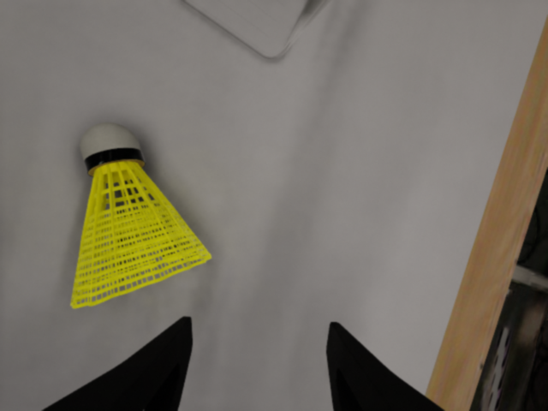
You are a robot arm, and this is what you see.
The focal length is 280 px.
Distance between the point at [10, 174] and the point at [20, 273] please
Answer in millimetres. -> Taking depth into account, the point at [10, 174] and the point at [20, 273] are 50 millimeters apart.
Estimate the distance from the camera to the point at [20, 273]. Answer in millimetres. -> Looking through the camera, the point at [20, 273] is about 141 millimeters away.
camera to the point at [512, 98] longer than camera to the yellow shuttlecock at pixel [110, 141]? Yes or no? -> Yes.
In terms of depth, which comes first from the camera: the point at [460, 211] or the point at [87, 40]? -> Of the point at [460, 211] and the point at [87, 40], the shallower in depth is the point at [87, 40].
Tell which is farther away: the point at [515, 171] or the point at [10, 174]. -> Of the point at [515, 171] and the point at [10, 174], the more distant from the viewpoint is the point at [515, 171].
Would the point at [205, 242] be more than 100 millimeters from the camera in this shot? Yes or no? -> Yes.
